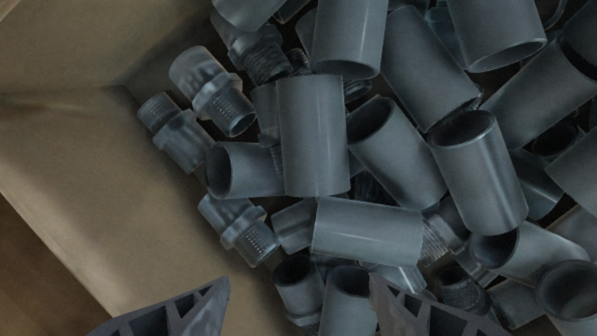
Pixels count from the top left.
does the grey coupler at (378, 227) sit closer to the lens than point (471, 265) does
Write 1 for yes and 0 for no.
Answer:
1
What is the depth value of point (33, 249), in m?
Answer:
It's 0.159m away.
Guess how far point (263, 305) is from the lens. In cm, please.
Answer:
22.7cm, roughly.
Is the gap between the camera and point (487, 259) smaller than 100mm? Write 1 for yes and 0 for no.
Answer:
0
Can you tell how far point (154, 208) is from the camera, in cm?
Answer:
19.5cm or so.
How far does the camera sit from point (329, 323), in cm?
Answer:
Around 19.9cm.
